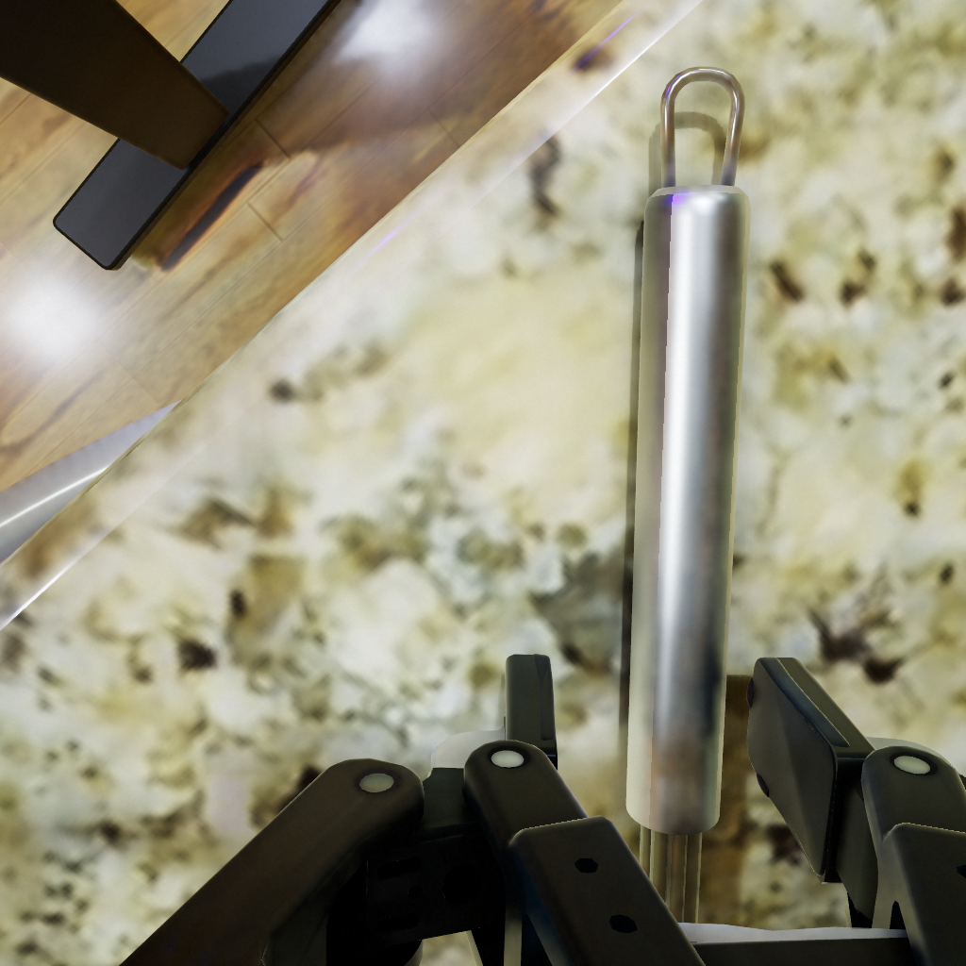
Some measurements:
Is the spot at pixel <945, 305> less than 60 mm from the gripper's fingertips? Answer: Nope.
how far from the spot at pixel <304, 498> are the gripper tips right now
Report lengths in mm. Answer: 76 mm.
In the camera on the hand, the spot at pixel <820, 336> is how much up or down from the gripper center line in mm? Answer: 68 mm up.
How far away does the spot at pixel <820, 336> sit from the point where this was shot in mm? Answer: 170 mm.
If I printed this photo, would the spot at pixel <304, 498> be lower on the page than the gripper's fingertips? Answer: Nope.
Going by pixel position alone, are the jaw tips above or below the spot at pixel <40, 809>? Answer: Above.
